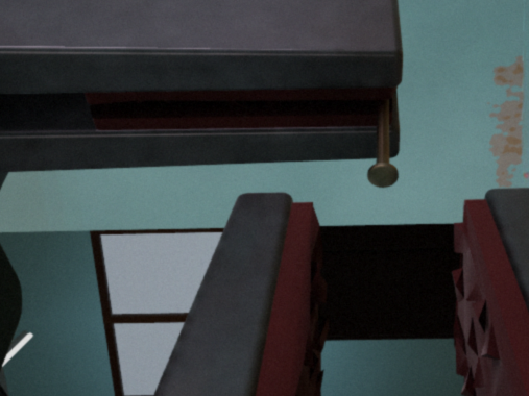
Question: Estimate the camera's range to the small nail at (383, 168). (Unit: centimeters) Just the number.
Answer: 8.5

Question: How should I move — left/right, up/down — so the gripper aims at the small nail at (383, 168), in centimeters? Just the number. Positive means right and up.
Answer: (0.0, 0.6)

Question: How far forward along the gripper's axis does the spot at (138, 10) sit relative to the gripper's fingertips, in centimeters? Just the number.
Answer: 3.1

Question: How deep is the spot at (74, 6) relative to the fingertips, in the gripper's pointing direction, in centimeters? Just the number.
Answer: 3.2

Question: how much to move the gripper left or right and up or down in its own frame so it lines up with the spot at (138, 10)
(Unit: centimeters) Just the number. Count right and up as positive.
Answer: (-3.1, 2.0)

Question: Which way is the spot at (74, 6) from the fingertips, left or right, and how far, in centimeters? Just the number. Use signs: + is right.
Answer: -4.0

